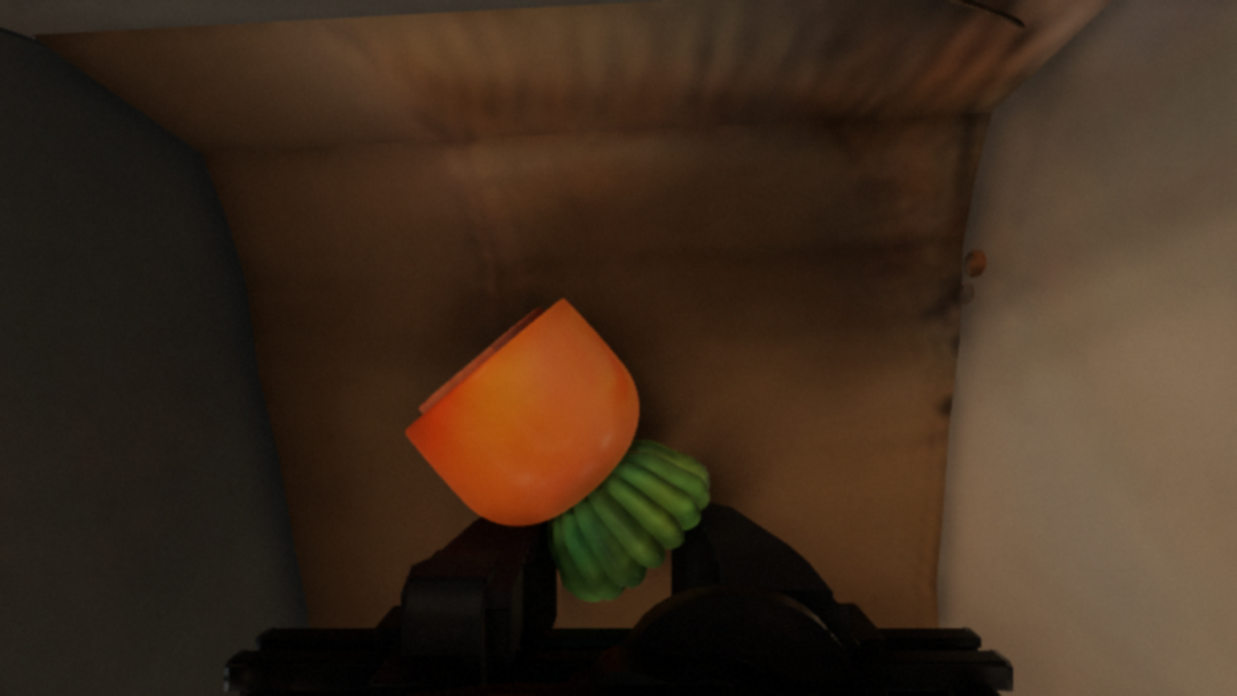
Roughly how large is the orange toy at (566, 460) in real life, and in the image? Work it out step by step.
Actual size ≈ 4.3 cm
Endpoints: (477, 356), (657, 566)
Size in pixels = √((657 − 477)² + (566 − 356)²) = 277 px
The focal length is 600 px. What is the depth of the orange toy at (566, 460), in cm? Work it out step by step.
Distance = focal length × actual size ÷ size in pixels = 600 × 4.3 ÷ 277 = 9.3 cm
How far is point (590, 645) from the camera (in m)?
0.08
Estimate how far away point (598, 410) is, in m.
0.09
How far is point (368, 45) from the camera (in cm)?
8.6
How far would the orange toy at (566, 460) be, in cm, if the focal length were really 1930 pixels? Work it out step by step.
Distance = focal length × actual size ÷ size in pixels = 1930 × 4.3 ÷ 277 = 30.0 cm
